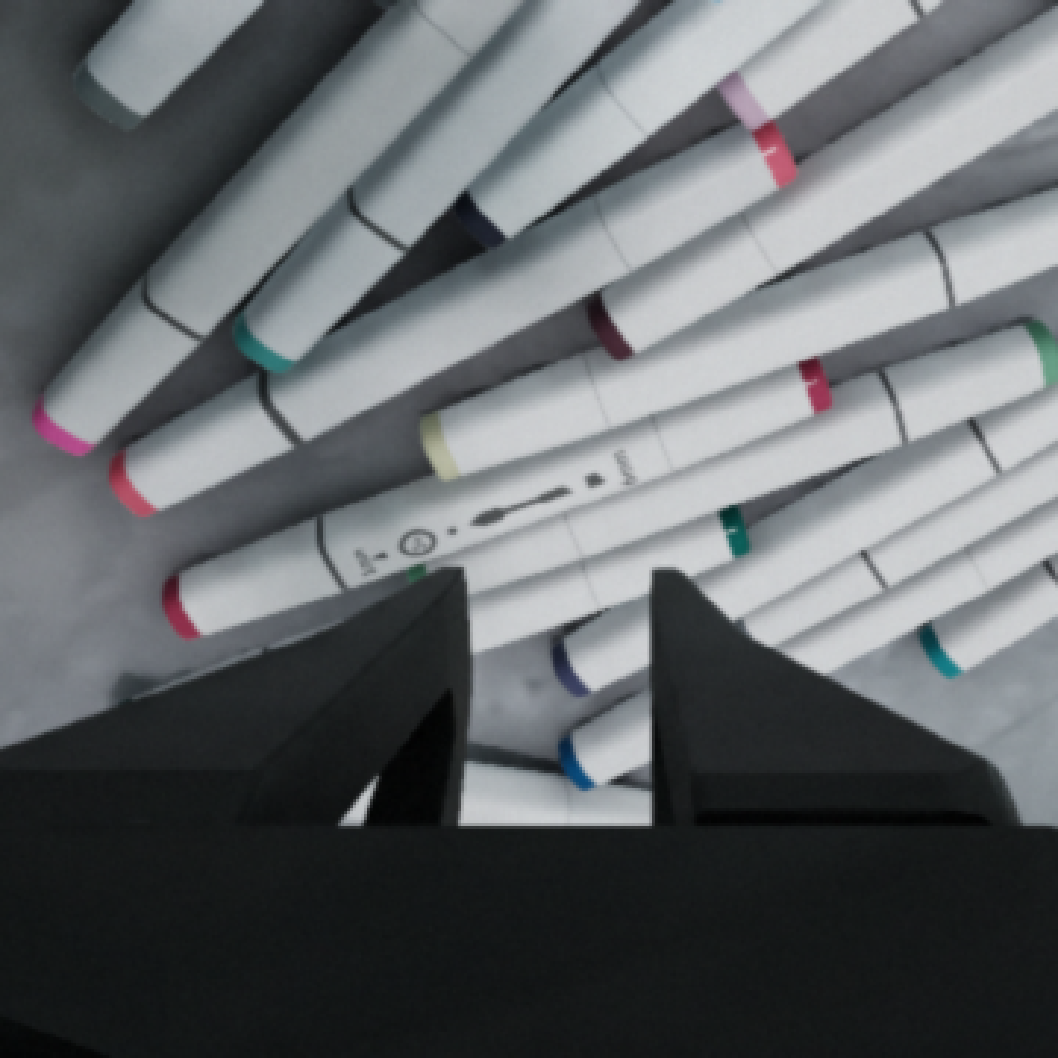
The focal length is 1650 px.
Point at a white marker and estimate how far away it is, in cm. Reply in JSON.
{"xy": [386, 365], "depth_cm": 32.8}
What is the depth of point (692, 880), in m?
0.092
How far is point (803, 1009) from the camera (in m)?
0.084
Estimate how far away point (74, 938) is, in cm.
9.0
